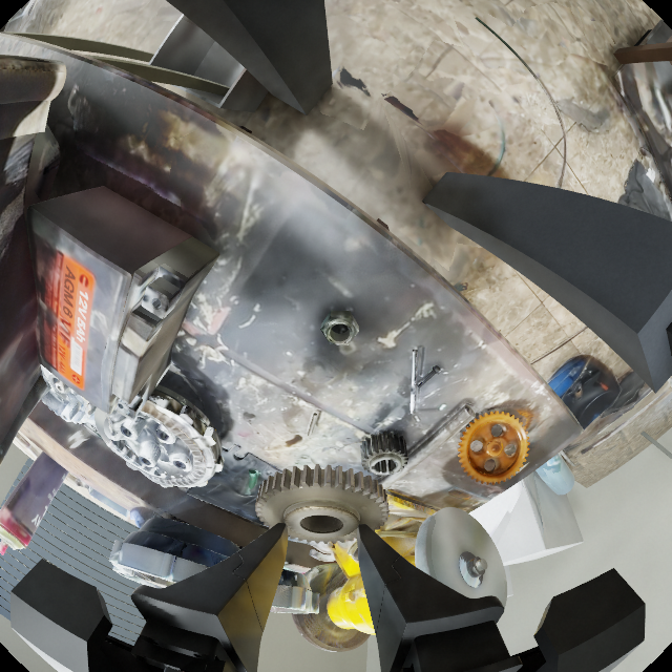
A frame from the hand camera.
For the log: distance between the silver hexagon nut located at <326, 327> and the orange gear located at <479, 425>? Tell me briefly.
It comes to 14.9 cm.
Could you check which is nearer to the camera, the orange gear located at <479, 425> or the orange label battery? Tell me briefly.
The orange label battery is closest.
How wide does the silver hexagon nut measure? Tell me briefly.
It measures about 2.2 cm.
